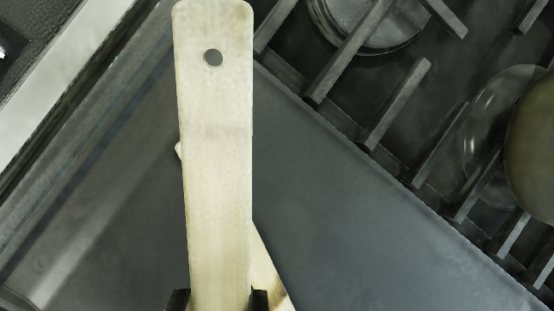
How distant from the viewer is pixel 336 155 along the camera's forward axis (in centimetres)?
37.2

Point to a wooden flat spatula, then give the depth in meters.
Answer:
(220, 100), 0.149 meters

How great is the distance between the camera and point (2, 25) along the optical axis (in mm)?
297

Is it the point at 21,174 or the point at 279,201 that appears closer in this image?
the point at 21,174

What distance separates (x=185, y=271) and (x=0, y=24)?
0.210m

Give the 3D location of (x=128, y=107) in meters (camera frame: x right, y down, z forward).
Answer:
(-0.099, -0.032, 0.309)

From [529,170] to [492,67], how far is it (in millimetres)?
126

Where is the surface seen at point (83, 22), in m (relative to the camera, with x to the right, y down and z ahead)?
(-0.130, -0.089, 0.305)

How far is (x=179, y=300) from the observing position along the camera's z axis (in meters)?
0.166

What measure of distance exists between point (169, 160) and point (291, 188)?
0.314 feet

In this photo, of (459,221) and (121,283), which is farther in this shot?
(459,221)

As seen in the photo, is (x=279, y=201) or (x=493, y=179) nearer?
(x=279, y=201)

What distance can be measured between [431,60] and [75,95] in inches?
12.39

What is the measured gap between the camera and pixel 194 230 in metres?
0.161

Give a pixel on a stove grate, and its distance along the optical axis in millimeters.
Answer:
[470, 192], 420 millimeters

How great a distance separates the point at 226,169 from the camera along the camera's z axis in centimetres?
15.6

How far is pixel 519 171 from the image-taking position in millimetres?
405

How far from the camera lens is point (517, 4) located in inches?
18.51

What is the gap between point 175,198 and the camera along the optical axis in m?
0.331
